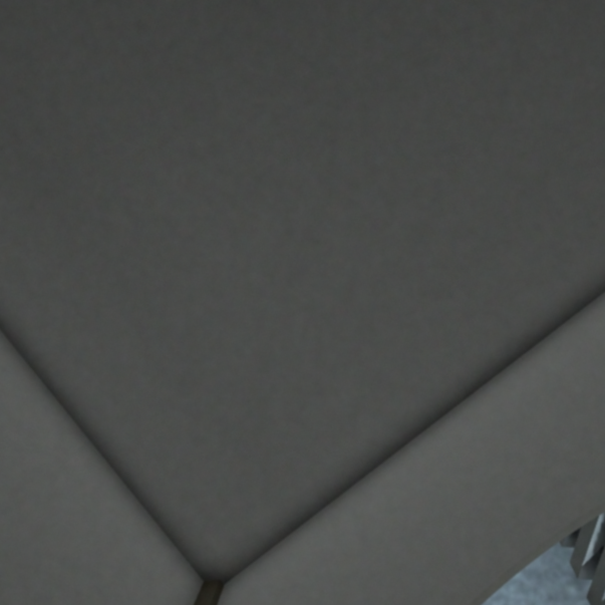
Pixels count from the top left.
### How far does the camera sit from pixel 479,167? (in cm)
Approximately 2.8 centimetres.

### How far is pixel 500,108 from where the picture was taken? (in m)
Looks like 0.028 metres.

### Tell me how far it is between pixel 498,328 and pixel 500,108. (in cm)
Looks like 1.2 centimetres.

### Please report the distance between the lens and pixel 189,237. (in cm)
Maybe 2.9 centimetres.

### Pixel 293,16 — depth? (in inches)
It's roughly 1.1 inches from the lens.

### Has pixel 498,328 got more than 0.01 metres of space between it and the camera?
yes

